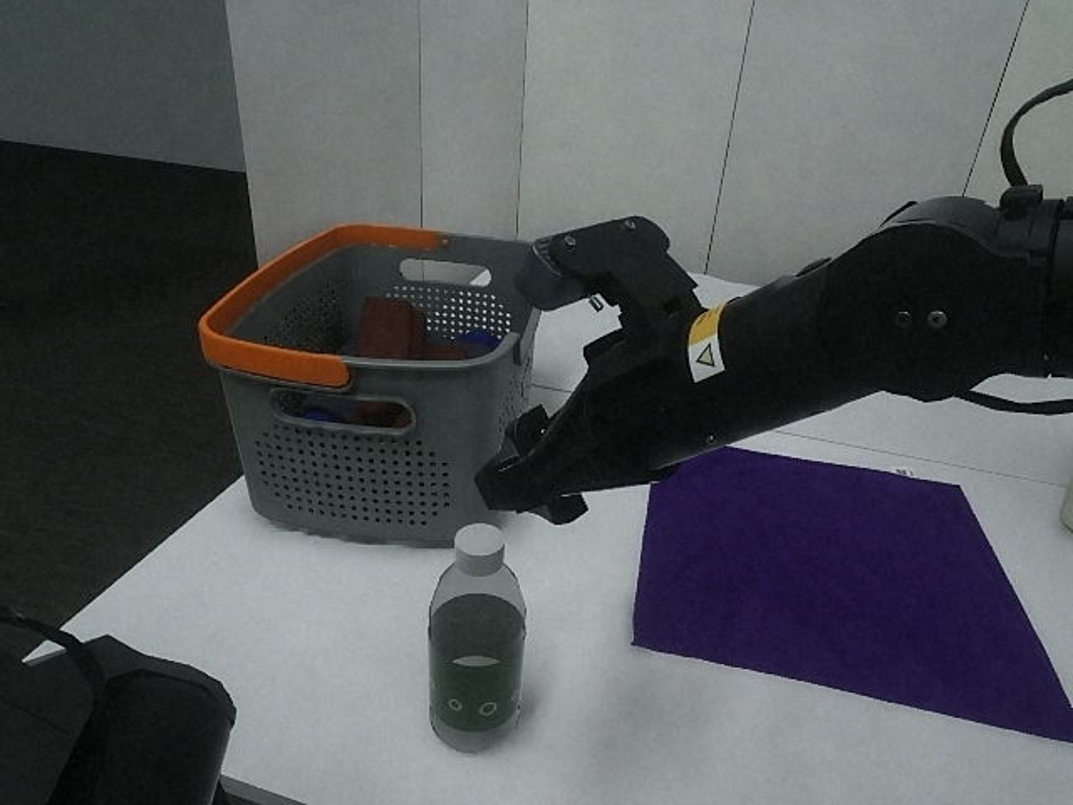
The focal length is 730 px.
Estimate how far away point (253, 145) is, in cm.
75.7
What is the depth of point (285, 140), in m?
0.80
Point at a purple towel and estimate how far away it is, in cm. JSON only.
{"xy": [892, 587], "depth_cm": 64.9}
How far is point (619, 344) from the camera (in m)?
0.34
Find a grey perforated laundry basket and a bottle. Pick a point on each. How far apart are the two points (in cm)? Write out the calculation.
Grey perforated laundry basket: pixel (327, 289), depth ≈ 84.5 cm
Bottle: pixel (471, 599), depth ≈ 43.0 cm
Offset across the image ≈ 32.1 cm
Depth offset = 84.5 - 43.0 = 41.5 cm
Straight-line distance = √(offset across the image² + depth offset²) = √(32.1² + 41.5²) = 52.5 cm
